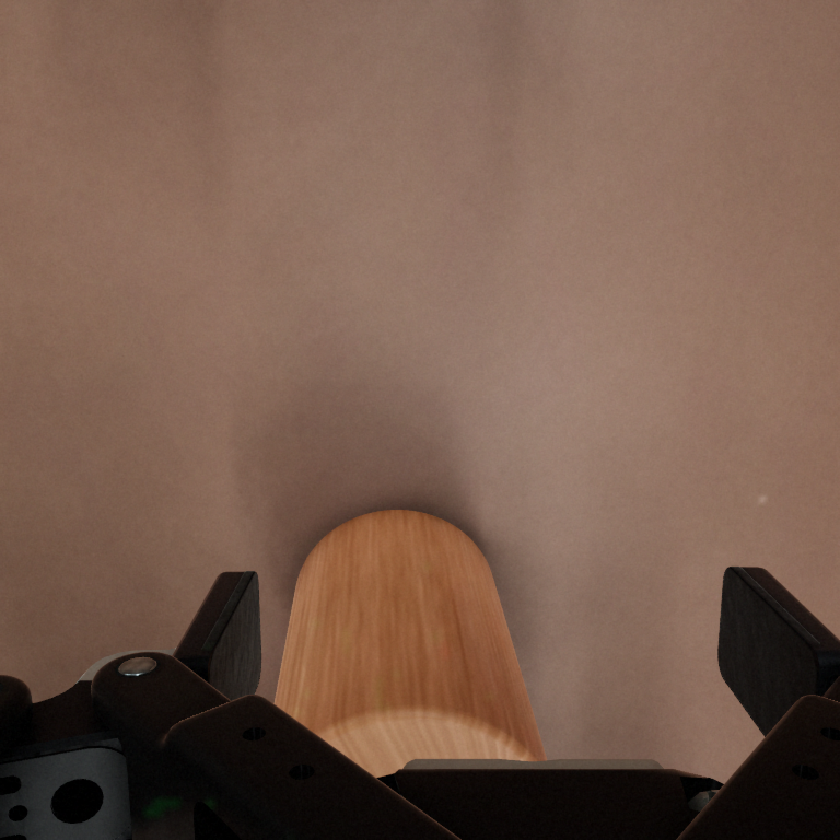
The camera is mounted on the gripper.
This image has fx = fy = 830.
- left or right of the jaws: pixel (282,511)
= left
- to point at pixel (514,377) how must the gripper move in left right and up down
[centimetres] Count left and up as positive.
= (-2.2, 2.3)
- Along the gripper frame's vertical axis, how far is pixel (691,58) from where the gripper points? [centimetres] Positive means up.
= 13.4
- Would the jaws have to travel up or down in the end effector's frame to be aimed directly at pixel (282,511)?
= down
